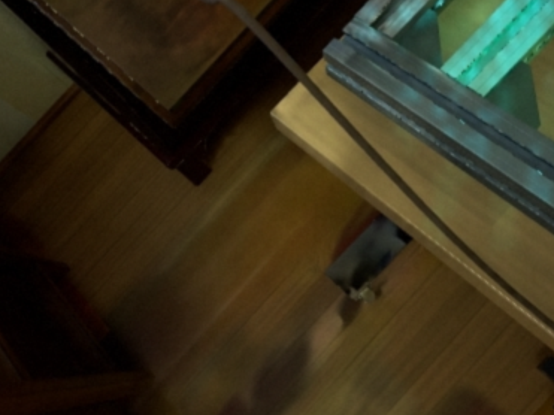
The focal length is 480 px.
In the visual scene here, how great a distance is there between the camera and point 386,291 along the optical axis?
109.2 cm

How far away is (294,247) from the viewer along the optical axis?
115.5 centimetres

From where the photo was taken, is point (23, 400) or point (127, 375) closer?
point (23, 400)

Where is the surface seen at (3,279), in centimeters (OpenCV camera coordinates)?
(-69.4, 18.4, 115.6)

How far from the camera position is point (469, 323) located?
104.7cm

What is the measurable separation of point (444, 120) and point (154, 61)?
24.8 cm

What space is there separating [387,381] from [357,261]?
0.257m

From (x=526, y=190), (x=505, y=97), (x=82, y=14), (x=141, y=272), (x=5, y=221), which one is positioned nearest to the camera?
(x=526, y=190)

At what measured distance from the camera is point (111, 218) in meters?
1.265

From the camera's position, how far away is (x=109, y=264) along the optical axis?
1.229 metres

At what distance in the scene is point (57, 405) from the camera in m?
0.804

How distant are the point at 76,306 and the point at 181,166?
47.5 centimetres

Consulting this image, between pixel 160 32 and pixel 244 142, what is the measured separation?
82.6 cm

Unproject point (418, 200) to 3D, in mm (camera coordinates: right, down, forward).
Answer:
(68, -3, 243)

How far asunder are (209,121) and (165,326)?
0.507m

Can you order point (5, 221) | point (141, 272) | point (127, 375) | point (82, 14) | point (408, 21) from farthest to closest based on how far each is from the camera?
point (5, 221), point (141, 272), point (127, 375), point (82, 14), point (408, 21)

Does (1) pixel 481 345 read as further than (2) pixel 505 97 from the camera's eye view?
Yes

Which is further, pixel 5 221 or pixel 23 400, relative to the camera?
pixel 5 221

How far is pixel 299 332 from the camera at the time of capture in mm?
1100

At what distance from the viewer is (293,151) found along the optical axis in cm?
122.2

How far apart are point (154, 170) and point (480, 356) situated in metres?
0.879

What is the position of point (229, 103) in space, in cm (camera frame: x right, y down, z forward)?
(-11.1, -23.6, 108.3)

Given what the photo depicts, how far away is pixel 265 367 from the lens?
109.2cm
